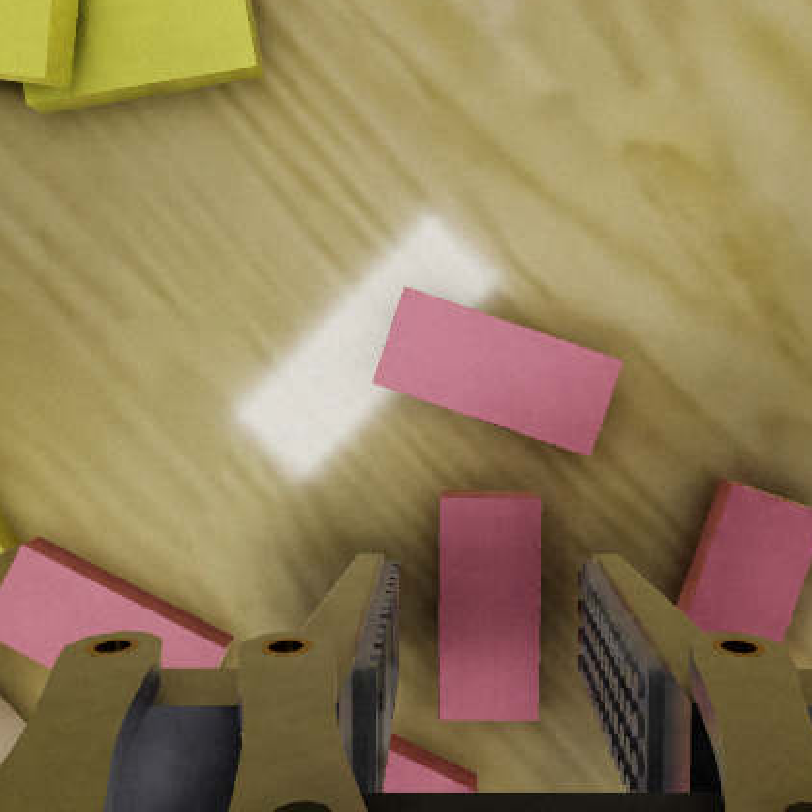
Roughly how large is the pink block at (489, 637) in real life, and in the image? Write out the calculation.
True span ≈ 4.6 cm
Edge pixels: (489, 490), (489, 720)
Span in pixels = 720 - 490 = 230 px
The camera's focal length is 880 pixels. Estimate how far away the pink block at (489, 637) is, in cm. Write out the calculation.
Depth = focal length × true span / span in pixels = 880 × 4.6 / 230 = 17.6 cm
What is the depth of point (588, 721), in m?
0.183
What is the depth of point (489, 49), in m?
0.176
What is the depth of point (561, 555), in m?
0.181
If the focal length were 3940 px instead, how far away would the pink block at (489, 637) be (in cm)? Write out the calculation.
Depth = focal length × true span / span in pixels = 3940 × 4.6 / 230 = 78.8 cm
